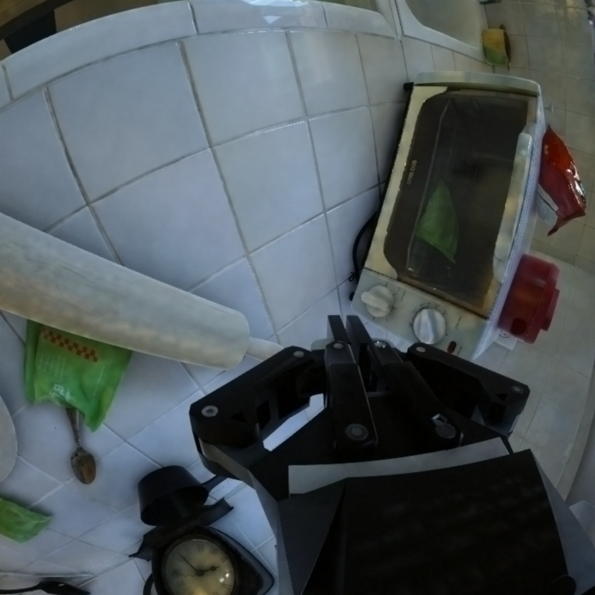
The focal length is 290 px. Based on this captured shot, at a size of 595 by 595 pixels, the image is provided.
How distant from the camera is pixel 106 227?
0.613 feet

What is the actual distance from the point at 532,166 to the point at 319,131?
24.2cm

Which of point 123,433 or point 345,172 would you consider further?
point 345,172

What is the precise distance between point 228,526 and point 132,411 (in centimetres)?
29.8

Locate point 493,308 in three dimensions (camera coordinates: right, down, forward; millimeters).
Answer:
(211, 12, 263)

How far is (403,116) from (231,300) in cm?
34.5

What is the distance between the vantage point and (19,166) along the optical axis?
4.80 inches

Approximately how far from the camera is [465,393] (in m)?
0.112

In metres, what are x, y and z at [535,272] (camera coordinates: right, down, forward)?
(0.306, -0.032, 0.285)

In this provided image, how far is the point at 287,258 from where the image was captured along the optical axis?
1.048ft

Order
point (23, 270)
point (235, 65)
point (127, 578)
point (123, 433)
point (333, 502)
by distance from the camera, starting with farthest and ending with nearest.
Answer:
point (127, 578), point (123, 433), point (235, 65), point (23, 270), point (333, 502)

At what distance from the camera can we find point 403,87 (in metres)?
0.333

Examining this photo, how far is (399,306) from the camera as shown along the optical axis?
1.105 ft

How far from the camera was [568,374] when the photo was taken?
16.63 inches

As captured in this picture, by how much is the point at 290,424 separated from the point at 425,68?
0.648 meters

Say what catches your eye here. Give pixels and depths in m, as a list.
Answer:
- black pot (165, 500): 0.312 m
- wooden rolling pin (90, 294): 0.149 m
- metal spoon (84, 472): 0.220 m
- red bag (555, 193): 0.252 m
- green packet (51, 517): 0.199 m
- red container (532, 302): 0.280 m

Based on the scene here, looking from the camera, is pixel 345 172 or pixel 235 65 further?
pixel 345 172

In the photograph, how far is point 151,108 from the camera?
0.562 ft
